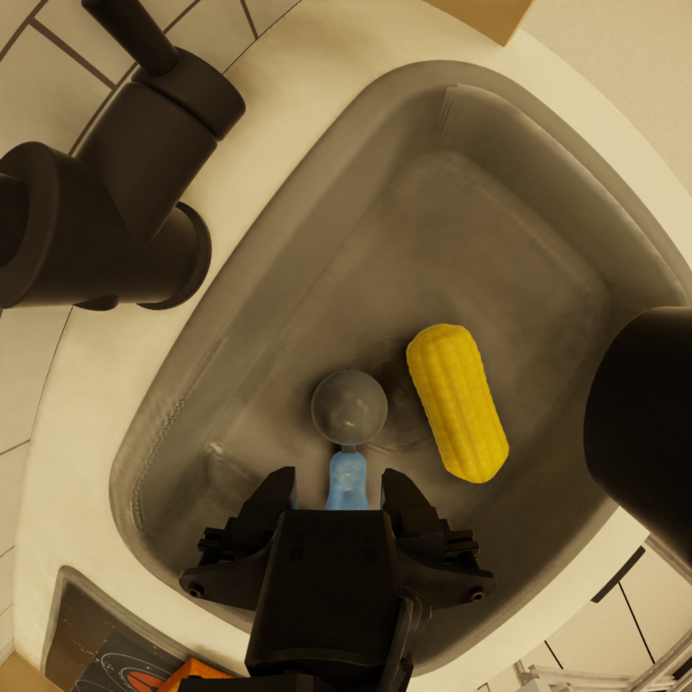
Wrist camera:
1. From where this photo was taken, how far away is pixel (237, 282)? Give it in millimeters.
About 100 mm from the camera.
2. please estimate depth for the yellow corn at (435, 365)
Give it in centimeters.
Approximately 14.0 cm.
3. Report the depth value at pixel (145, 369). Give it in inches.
Pixel (145, 369) sits about 4.3 in away.
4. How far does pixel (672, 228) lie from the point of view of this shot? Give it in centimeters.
Estimated at 9.9 cm.
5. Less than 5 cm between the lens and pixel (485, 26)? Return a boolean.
False
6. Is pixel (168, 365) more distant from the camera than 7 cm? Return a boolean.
True
